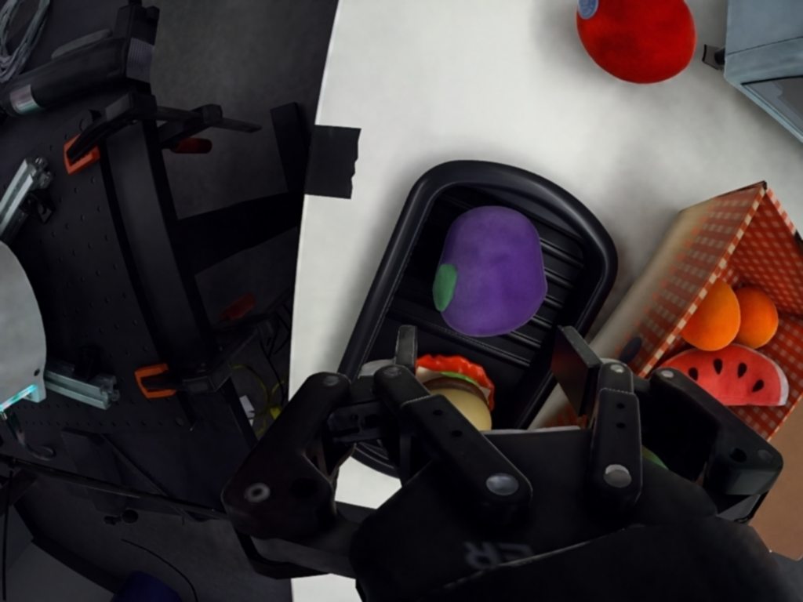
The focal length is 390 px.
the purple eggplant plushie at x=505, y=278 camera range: 8 inches.
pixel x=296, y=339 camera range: 12 inches.
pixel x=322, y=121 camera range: 10 inches.
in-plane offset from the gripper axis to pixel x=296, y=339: Left 5 inches and down 2 inches.
